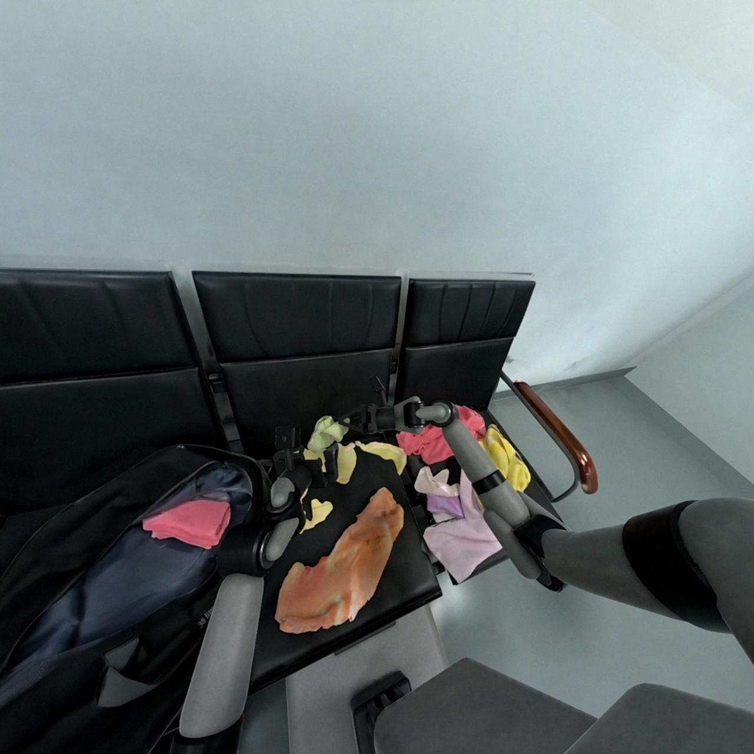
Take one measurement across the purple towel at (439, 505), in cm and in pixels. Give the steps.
True size ≈ 11.0 cm
Endpoints: (427, 504), (461, 507)
Size in pixels = √((461 - 427)² + (507 - 504)²) = 34 px
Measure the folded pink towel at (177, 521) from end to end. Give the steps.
True size ≈ 20.9 cm
Endpoints: (143, 519), (226, 526)
Size in pixels = √((226 - 143)² + (526 - 519)²) = 83 px
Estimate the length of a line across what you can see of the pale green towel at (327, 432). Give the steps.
True size ≈ 9.3 cm
Endpoints: (315, 453), (335, 422)
Size in pixels = √((335 - 315)² + (453 - 422)²) = 37 px
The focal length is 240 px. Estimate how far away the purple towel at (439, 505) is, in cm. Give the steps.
Distance = focal length · true size / size in pixels = 240 · 11.0 / 34 = 77.6 cm
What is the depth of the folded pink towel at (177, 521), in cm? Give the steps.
Distance = focal length · true size / size in pixels = 240 · 20.9 / 83 = 60.4 cm
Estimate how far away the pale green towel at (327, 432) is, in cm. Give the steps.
Distance = focal length · true size / size in pixels = 240 · 9.3 / 37 = 60.3 cm
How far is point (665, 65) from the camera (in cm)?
52.2
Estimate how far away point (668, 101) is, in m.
0.580
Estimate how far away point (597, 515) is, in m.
1.349
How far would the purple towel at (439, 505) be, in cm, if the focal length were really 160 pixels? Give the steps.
Distance = focal length · true size / size in pixels = 160 · 11.0 / 34 = 51.8 cm
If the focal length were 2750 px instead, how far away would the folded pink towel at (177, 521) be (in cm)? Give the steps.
Distance = focal length · true size / size in pixels = 2750 · 20.9 / 83 = 692.5 cm
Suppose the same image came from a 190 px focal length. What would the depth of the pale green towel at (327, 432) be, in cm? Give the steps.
Distance = focal length · true size / size in pixels = 190 · 9.3 / 37 = 47.8 cm
